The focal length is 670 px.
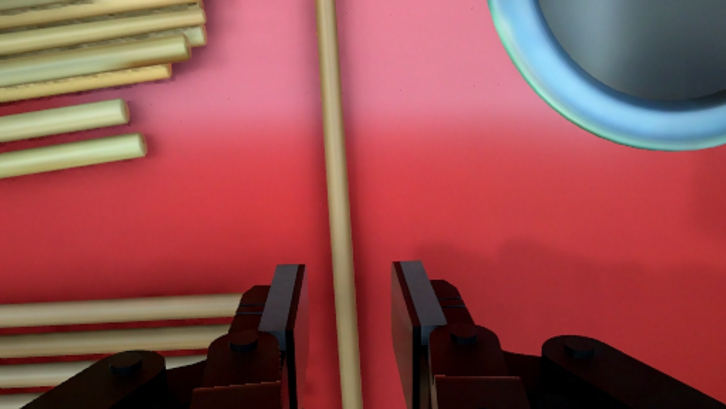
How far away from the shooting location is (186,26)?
0.188 meters

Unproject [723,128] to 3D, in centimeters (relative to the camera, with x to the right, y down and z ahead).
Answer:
(11.2, -2.4, 20.7)

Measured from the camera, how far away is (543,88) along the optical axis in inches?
7.99

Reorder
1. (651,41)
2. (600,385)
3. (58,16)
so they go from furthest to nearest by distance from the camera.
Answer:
1. (651,41)
2. (58,16)
3. (600,385)

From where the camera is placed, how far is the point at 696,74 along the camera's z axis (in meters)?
0.211

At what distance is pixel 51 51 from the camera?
0.191m

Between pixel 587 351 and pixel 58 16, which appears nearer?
pixel 587 351

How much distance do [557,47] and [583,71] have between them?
0.037 ft

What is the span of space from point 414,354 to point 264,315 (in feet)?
0.097

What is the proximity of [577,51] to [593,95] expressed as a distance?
0.015m

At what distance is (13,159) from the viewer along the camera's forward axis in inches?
7.74

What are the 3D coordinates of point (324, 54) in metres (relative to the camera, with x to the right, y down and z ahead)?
(-0.011, -0.044, 0.194)

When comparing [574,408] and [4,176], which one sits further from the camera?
[4,176]

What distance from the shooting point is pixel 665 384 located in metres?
0.101

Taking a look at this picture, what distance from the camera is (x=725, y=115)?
206mm

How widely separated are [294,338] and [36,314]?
0.122 meters

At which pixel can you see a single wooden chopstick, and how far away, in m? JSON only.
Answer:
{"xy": [345, 281], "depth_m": 0.208}

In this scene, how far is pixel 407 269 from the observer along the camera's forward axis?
0.150 meters
